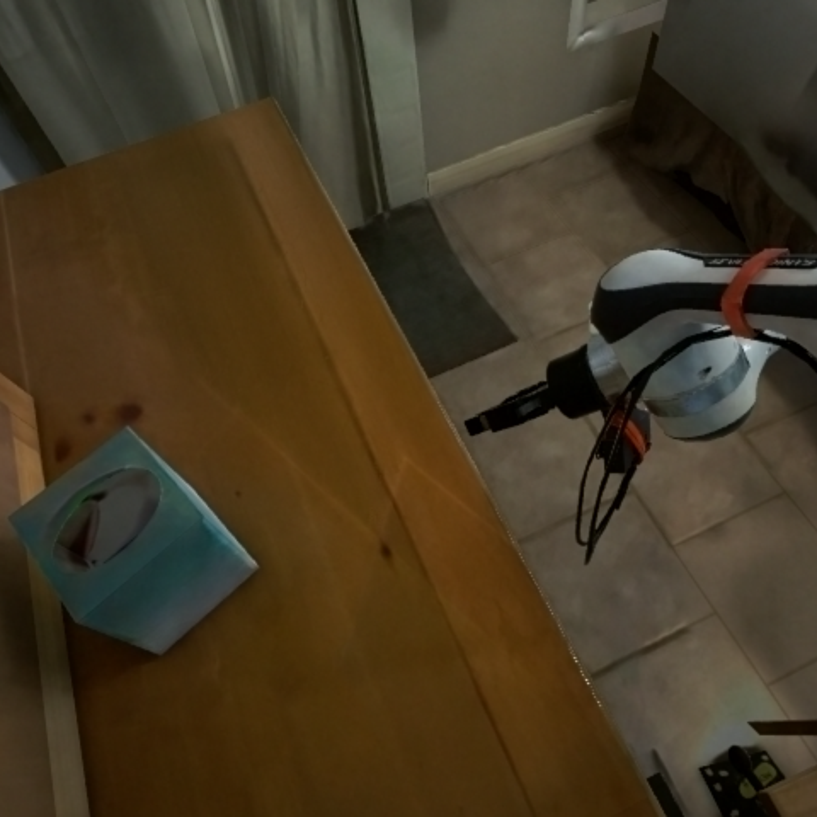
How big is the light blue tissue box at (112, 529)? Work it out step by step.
True size ≈ 16.5 cm
Opposite edges: (64, 473), (193, 625)
Size in the image = √((193 - 64)² + (625 - 473)²) = 199 px
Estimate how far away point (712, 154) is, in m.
1.835
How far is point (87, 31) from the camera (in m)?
1.331
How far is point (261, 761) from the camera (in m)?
0.507
